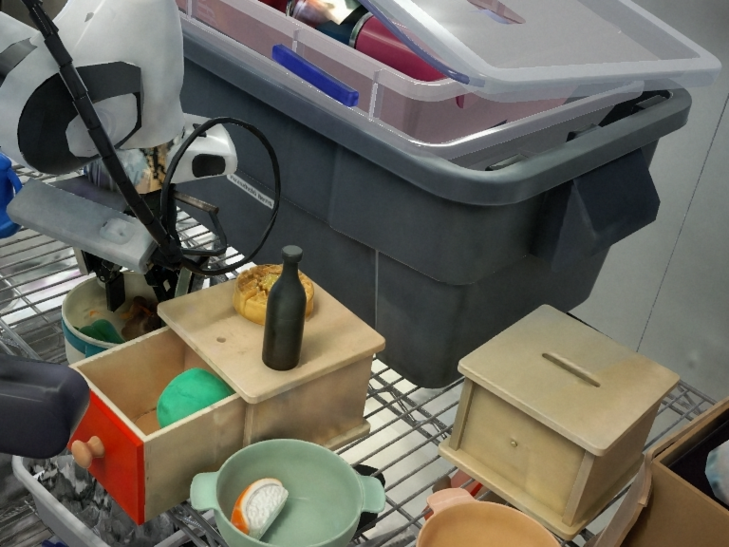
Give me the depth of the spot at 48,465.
1452 millimeters
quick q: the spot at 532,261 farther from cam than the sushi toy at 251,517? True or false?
true
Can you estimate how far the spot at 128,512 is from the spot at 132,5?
399 millimeters
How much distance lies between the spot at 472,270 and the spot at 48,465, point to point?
866 millimeters
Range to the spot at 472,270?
873 millimeters
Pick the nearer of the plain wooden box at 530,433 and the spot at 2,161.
the plain wooden box at 530,433
